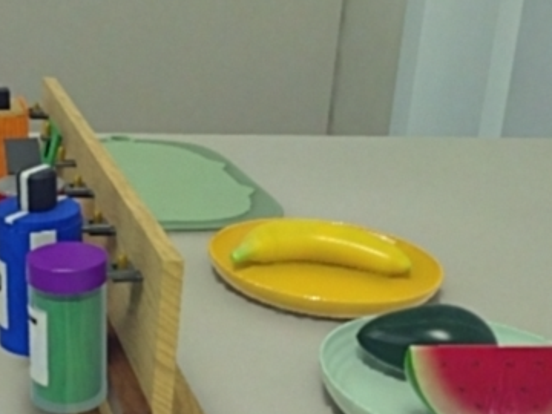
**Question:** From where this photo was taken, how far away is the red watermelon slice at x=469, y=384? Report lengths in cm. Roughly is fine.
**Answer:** It's about 64 cm away.

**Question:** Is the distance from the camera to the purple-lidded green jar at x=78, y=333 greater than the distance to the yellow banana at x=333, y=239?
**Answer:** No

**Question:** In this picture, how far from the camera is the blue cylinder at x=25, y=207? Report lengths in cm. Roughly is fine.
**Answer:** 55 cm, roughly.

